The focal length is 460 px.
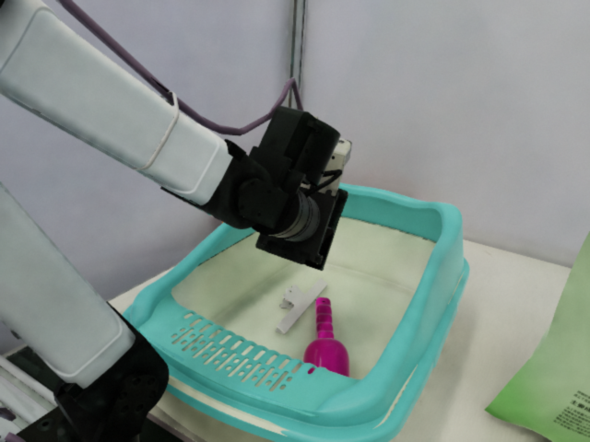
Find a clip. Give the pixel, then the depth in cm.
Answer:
(291, 300), 70.4 cm

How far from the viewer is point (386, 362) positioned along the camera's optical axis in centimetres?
43.1

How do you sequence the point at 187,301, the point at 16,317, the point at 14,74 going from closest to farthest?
1. the point at 14,74
2. the point at 16,317
3. the point at 187,301

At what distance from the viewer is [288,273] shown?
2.670ft

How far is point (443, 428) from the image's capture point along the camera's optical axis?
519 millimetres

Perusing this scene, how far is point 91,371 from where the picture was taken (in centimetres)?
33.6

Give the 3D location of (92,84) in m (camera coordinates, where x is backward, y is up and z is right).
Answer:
(-0.282, 0.083, -0.123)

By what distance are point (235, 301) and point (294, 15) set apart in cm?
65.6

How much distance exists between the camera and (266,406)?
403mm

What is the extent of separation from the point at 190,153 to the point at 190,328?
8.60 inches

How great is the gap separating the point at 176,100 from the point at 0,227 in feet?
0.46

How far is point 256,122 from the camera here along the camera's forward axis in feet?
1.45

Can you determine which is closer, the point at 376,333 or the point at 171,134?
the point at 171,134

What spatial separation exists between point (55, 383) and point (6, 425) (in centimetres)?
7.9

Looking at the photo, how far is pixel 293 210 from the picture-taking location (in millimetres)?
441

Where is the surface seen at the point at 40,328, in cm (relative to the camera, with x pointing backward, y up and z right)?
(-30.7, -7.1, -16.8)

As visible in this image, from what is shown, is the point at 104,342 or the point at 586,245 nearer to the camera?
the point at 104,342

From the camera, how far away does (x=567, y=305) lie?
459mm
